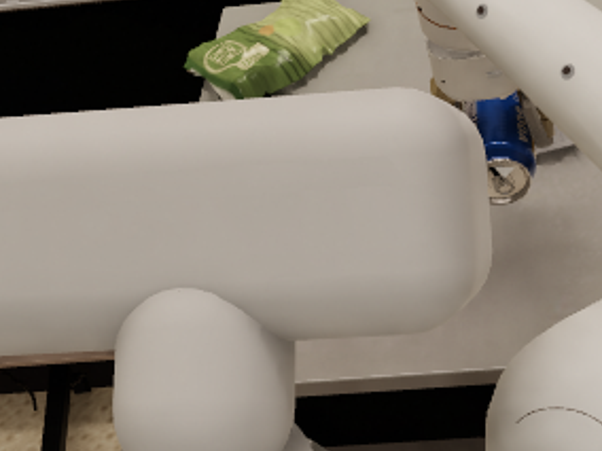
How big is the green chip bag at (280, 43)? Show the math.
True size ≈ 18.4 cm
Edges: (211, 85), (341, 6)
Apparent size = √((341 − 211)² + (85 − 6)²) = 152 px
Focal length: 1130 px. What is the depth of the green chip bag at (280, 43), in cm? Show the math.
Distance from the camera = focal length × true size / apparent size = 1130 × 18.4 / 152 = 136.8 cm
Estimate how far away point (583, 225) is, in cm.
109.9
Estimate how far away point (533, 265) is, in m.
1.071
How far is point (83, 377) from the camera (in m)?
2.119
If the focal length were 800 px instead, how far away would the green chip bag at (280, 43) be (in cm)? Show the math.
Distance from the camera = focal length × true size / apparent size = 800 × 18.4 / 152 = 96.8 cm
